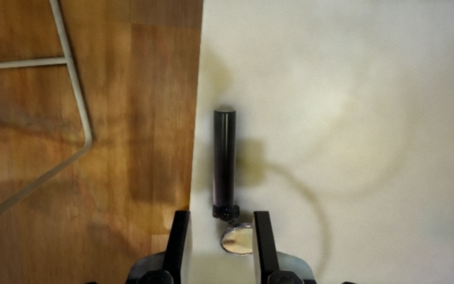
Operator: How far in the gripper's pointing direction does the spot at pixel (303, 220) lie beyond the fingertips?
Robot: Looking down the gripper's axis, the fingertips are behind the spot at pixel (303, 220) by 4.3 cm.
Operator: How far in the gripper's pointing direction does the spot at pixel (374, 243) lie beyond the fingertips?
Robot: Looking down the gripper's axis, the fingertips are behind the spot at pixel (374, 243) by 4.1 cm.
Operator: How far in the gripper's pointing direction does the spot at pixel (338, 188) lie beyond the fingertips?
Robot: Looking down the gripper's axis, the fingertips are behind the spot at pixel (338, 188) by 4.6 cm.
